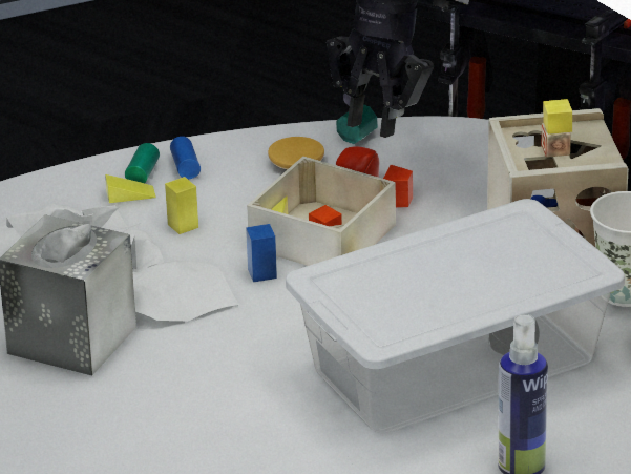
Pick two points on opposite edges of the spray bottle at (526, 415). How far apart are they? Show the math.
Real size ~ 5.0 cm
Edges: (498, 415), (546, 416)
Size in pixels = sqrt((546 - 498)**2 + (416 - 415)**2) = 48 px
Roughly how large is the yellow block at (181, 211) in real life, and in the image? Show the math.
Real size ~ 6.7 cm
Edges: (180, 178), (183, 233)
Size in pixels = sqrt((183 - 180)**2 + (233 - 178)**2) = 55 px
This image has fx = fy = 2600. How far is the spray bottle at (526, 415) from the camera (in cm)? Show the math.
Distance = focal length * real size / size in pixels = 2600 * 5.0 / 48 = 270.8 cm
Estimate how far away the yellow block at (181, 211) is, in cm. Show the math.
Distance = focal length * real size / size in pixels = 2600 * 6.7 / 55 = 316.7 cm
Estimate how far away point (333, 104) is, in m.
4.887
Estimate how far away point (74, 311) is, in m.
2.904
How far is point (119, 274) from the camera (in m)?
2.950
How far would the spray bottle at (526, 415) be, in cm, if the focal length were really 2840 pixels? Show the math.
Distance = focal length * real size / size in pixels = 2840 * 5.0 / 48 = 295.8 cm
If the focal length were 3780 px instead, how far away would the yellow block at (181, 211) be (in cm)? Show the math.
Distance = focal length * real size / size in pixels = 3780 * 6.7 / 55 = 460.5 cm
